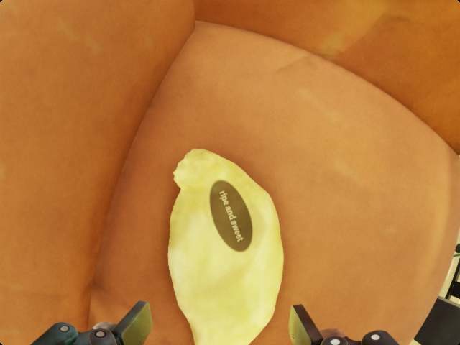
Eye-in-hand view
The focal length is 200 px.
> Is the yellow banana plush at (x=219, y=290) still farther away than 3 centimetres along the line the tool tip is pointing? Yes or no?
No
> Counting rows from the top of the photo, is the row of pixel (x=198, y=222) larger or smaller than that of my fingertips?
Smaller
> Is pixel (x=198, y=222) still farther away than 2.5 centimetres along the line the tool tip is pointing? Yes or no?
No
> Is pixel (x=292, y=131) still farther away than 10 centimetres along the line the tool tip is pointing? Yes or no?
No
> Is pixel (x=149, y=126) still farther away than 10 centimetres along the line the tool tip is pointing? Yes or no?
No
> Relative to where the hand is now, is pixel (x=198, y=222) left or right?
Left
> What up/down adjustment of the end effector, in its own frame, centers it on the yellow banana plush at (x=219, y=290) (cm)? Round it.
Up by 1 centimetre
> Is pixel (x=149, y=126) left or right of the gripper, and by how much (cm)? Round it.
Left by 7 centimetres
